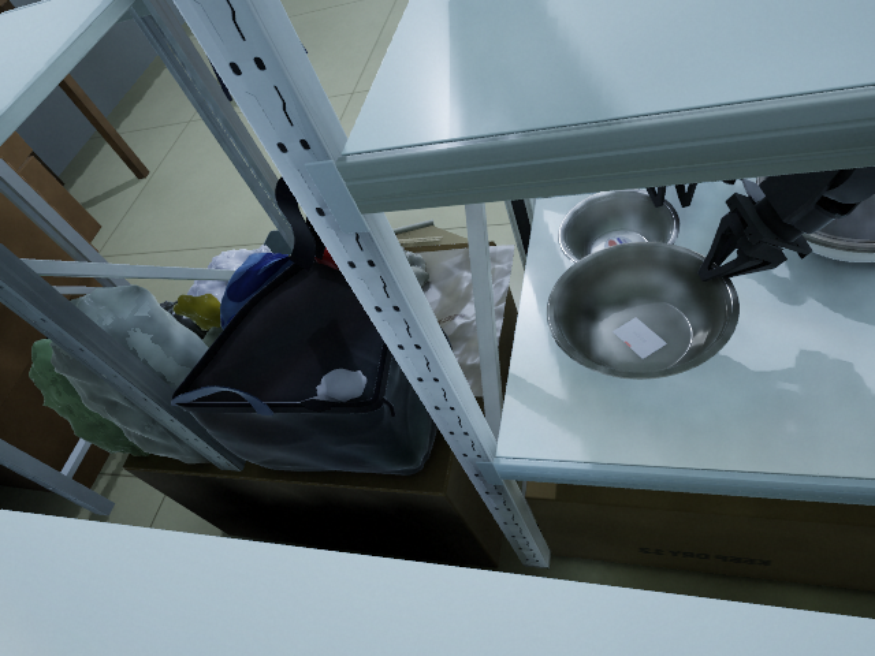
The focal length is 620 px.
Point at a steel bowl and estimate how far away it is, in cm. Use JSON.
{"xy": [604, 310], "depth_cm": 81.5}
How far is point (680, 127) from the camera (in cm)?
35.1
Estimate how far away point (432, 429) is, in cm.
92.0
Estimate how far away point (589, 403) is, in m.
0.796
